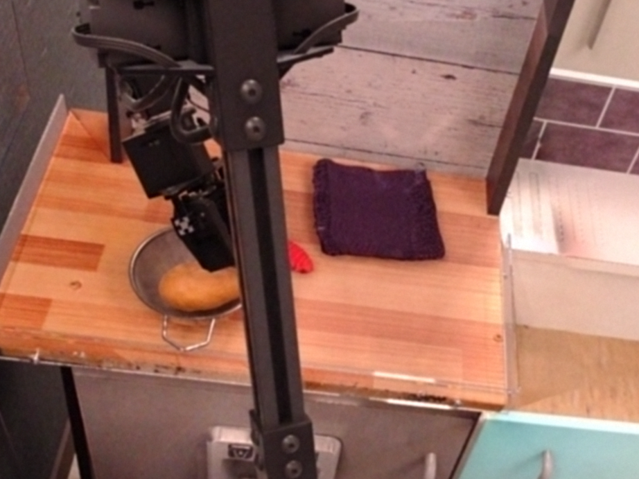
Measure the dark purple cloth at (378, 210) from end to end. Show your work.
Real size ≈ 10.9 cm
Opposite edges: (313, 206), (436, 214)
Size in pixels = sqrt((436 - 313)^2 + (214 - 206)^2) = 123 px
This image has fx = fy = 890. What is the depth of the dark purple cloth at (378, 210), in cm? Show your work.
Depth = focal length * real size / size in pixels = 890 * 10.9 / 123 = 78.9 cm
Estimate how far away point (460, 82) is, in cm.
75.0
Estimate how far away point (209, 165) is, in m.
0.64
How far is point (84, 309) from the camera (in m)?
0.69
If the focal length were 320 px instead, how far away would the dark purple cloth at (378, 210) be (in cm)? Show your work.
Depth = focal length * real size / size in pixels = 320 * 10.9 / 123 = 28.4 cm
